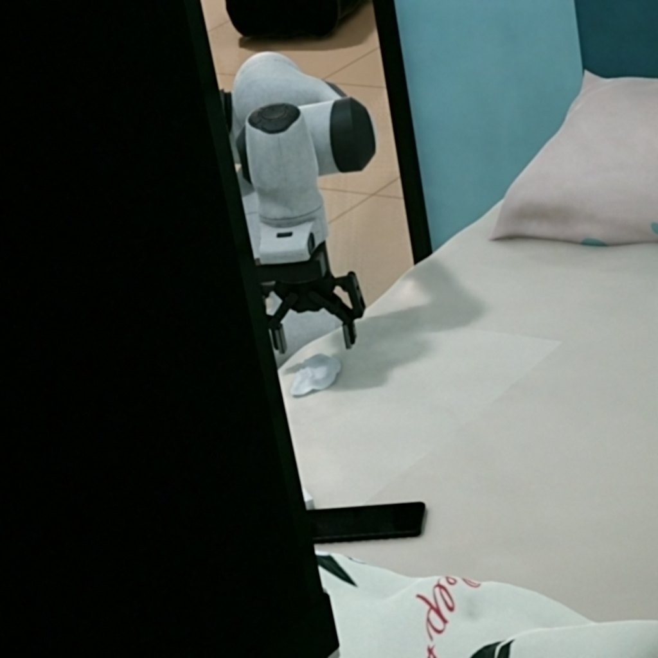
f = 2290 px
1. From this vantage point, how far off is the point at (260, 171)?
Looks like 2.9 m.
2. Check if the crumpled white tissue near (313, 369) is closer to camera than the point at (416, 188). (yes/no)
Yes
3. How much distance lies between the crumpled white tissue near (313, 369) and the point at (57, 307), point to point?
It comes to 1.7 m.
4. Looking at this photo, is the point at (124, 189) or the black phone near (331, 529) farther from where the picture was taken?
The black phone near (331, 529) is deeper.
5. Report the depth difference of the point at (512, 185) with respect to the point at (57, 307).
2.0 m behind.
